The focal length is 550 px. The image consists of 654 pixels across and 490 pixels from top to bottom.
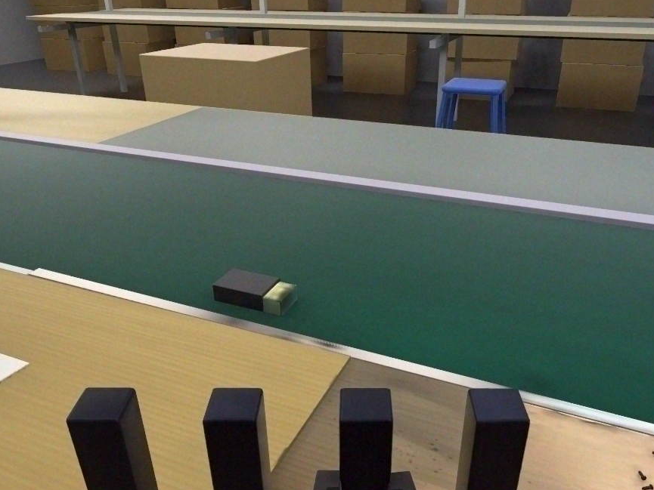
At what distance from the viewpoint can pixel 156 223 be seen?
0.692 m

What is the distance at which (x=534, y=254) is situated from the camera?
595mm

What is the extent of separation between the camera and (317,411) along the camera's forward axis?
15.15 inches

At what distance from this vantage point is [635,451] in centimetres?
34.4

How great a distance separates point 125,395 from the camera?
176 mm

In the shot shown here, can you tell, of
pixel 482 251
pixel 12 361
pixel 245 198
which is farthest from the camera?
pixel 245 198

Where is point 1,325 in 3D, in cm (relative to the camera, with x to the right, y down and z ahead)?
(-27.7, 6.9, 48.5)

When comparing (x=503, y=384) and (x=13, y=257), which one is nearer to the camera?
(x=503, y=384)

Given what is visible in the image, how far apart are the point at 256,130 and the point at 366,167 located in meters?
0.303

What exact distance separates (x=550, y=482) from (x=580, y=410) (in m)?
0.071

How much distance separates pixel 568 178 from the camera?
792 mm

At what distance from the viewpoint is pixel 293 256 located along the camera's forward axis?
1.983 ft

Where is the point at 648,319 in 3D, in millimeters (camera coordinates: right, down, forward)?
(284, 66, 478)

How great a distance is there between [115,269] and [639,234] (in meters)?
0.589

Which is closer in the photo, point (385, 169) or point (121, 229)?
point (121, 229)

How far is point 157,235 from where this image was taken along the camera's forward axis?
2.165 ft

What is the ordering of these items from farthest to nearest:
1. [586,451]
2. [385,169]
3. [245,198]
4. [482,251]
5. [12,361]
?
[385,169], [245,198], [482,251], [12,361], [586,451]

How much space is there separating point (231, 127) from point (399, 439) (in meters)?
0.852

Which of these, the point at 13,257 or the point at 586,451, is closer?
the point at 586,451

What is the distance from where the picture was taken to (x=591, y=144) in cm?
94.4

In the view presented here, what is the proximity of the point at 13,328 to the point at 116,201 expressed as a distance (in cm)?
31.3

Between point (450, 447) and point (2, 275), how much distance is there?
465 mm

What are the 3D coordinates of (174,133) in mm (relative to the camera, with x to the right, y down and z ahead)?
(-289, -213, 1061)
